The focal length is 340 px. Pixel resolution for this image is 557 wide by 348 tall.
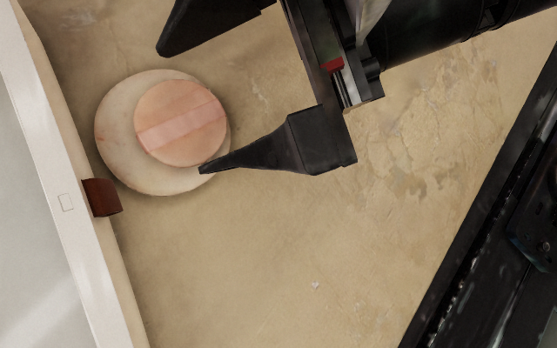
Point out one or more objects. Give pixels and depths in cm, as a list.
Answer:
- small pink powder puff [196, 135]: 23.2 cm

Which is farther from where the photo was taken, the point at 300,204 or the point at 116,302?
the point at 300,204

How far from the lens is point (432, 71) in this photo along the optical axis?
348 millimetres

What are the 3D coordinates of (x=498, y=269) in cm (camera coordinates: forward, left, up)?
(34.1, -22.0, -9.5)

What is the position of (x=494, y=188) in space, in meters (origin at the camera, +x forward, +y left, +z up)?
(0.376, -0.238, -0.016)

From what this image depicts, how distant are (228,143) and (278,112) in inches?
2.22

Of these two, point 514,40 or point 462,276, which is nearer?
point 462,276

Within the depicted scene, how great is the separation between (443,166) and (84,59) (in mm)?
322

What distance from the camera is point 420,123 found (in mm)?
335

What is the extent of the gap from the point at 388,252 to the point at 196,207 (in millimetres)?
173

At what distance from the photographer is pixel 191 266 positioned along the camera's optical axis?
0.24 meters

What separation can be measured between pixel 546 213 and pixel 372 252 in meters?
0.21

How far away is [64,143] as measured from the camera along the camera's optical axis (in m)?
0.16

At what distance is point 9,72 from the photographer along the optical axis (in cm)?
15.3

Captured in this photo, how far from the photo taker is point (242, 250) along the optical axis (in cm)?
25.7

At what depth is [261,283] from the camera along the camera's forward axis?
10.21 inches

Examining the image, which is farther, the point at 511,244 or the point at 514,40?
the point at 514,40

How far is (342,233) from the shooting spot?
289mm
